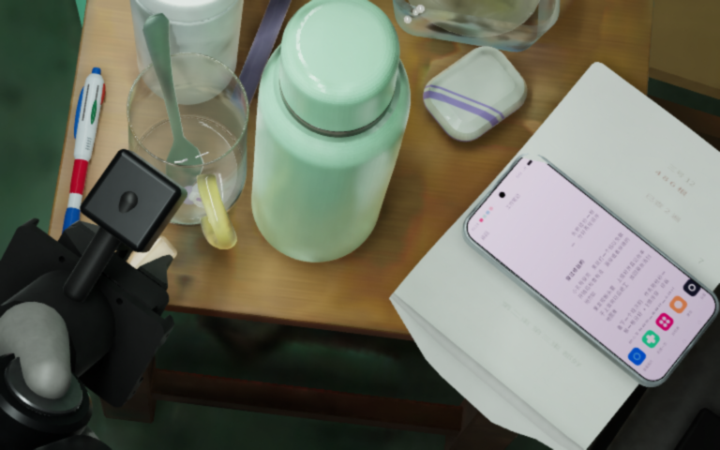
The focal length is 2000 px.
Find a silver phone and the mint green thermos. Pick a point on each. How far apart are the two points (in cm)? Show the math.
Silver phone: at (640, 308), depth ≈ 124.0 cm
Mint green thermos: at (345, 180), depth ≈ 109.7 cm
Offset in the image plane ≈ 19.7 cm
Depth offset = 124.0 − 109.7 = 14.3 cm
Distance = √(offset in the image plane² + depth offset²) = √(19.7² + 14.3²) = 24.3 cm
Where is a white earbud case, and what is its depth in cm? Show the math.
Pixel: (475, 99)
Edges: (436, 121), (513, 65)
Size in the image = √((513 − 436)² + (121 − 65)²) = 95 px
Real size ≈ 6.1 cm
Distance = focal length × real size / size in the image = 2000 × 6.1 / 95 = 128.4 cm
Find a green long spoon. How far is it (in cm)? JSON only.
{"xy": [159, 47], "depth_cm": 113.8}
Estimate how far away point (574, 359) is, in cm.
123.8
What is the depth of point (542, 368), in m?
1.236
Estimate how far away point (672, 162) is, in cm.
127.8
